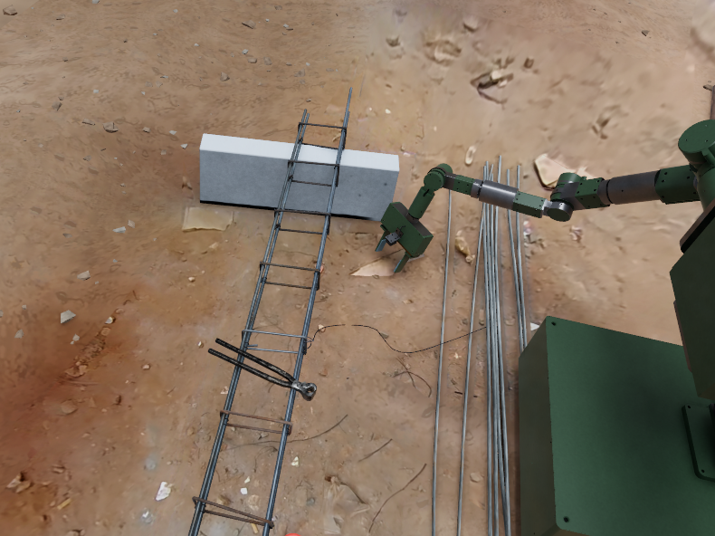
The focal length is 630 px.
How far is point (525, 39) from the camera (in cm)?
289.6
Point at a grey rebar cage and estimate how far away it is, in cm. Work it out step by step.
Location: (228, 401)
Endpoints: (202, 483), (275, 499)
Size in pixels = √((275 - 202)² + (499 - 483)²) = 75 px
Actual size ≈ 13.7 cm
Depth = focal length × actual size / size in pixels = 630 × 13.7 / 75 = 115.1 cm
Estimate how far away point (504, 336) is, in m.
1.78
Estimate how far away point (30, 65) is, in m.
2.31
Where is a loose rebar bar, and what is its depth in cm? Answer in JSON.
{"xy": [496, 497], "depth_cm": 146.3}
